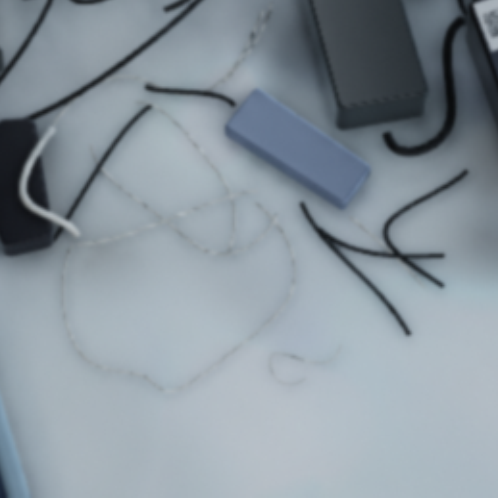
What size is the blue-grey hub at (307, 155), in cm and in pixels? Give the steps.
Physical span ≈ 13.1 cm
Opposite edges: (238, 109), (359, 190)
Span in pixels = √((359 − 238)² + (190 − 109)²) = 146 px
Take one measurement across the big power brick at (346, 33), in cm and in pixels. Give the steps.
Physical span ≈ 8.6 cm
Opposite edges: (313, 42), (407, 17)
Span in pixels = √((407 − 313)² + (42 − 17)²) = 97 px
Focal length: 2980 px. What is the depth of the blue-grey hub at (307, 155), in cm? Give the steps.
Depth = focal length × physical span ÷ span in pixels = 2980 × 13.1 ÷ 146 = 267.4 cm
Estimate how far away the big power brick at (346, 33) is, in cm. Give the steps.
Depth = focal length × physical span ÷ span in pixels = 2980 × 8.6 ÷ 97 = 264.2 cm
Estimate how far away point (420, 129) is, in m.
2.64
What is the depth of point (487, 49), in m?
2.60
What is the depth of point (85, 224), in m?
2.62
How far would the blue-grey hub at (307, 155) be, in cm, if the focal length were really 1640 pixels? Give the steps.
Depth = focal length × physical span ÷ span in pixels = 1640 × 13.1 ÷ 146 = 147.2 cm
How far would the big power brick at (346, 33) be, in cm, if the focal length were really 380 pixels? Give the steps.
Depth = focal length × physical span ÷ span in pixels = 380 × 8.6 ÷ 97 = 33.7 cm
